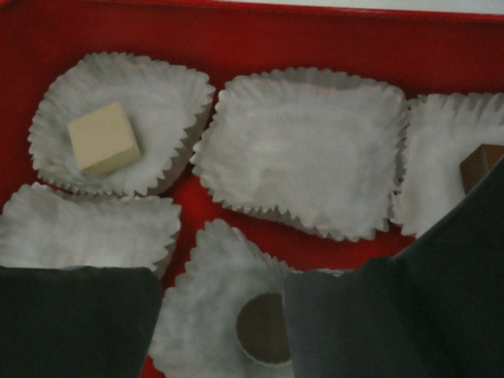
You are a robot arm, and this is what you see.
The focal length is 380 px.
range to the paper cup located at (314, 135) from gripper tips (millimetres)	94
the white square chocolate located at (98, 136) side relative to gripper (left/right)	left
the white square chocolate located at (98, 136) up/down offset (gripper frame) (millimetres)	up by 3
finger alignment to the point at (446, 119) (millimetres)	right by 92 and up by 15
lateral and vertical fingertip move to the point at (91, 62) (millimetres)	left by 69 and up by 32
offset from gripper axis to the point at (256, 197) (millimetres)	right by 11 and down by 18
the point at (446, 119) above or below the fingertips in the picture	above
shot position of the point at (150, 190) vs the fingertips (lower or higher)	higher
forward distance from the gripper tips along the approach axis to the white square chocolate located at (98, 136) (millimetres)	86
